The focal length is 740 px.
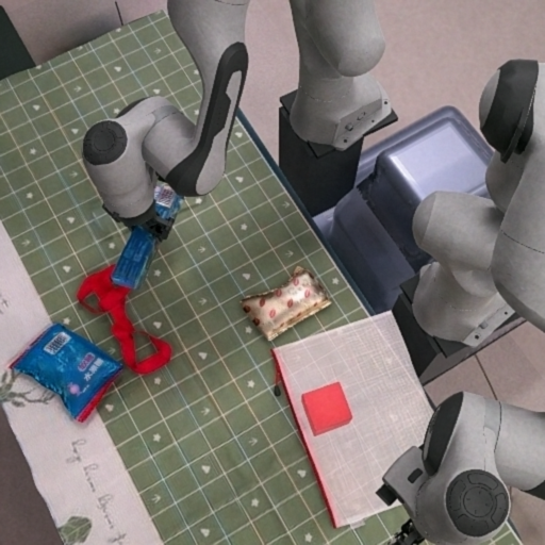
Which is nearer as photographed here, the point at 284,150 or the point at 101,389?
the point at 101,389

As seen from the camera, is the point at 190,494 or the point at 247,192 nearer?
the point at 190,494

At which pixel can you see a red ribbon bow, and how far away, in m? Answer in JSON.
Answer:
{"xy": [114, 304], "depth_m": 1.447}

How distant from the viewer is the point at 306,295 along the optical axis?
1445 mm

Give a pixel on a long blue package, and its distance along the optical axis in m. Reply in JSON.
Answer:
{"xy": [124, 274], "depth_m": 1.357}

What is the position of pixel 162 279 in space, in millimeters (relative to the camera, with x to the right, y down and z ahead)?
(-222, 14, 1485)

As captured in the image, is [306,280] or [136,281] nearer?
[136,281]

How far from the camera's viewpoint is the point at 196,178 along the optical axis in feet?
3.644

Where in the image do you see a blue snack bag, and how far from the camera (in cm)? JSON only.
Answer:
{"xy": [73, 375], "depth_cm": 138.1}

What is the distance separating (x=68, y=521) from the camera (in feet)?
4.325

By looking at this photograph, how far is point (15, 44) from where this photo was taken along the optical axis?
8.472ft

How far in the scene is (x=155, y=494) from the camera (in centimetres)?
133.4

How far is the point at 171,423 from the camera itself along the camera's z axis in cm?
138.0

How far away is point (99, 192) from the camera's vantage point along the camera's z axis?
1184 mm

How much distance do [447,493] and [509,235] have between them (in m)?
0.291

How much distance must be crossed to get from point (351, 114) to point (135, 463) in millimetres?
816

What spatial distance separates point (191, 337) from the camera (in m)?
1.440

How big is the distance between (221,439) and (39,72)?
3.034ft

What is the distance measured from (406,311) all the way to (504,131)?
0.707 metres

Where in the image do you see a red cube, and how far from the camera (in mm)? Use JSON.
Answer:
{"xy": [335, 413], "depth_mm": 1313}

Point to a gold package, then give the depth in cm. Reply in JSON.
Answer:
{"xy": [299, 291], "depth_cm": 144.9}

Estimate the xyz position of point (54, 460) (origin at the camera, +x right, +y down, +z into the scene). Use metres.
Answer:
(-0.401, 0.346, 1.357)
